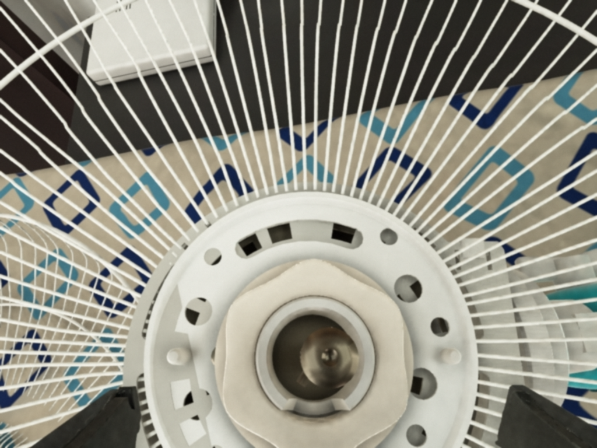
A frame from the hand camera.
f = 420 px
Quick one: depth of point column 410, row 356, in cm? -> 12.1 centimeters
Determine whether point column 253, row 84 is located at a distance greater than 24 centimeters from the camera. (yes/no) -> Yes
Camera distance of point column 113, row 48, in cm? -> 53.0 centimeters
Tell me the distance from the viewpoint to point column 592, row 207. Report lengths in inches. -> 10.6 inches
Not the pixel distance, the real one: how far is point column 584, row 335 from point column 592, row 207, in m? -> 0.157 meters
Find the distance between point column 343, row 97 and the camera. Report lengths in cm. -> 46.7 centimeters
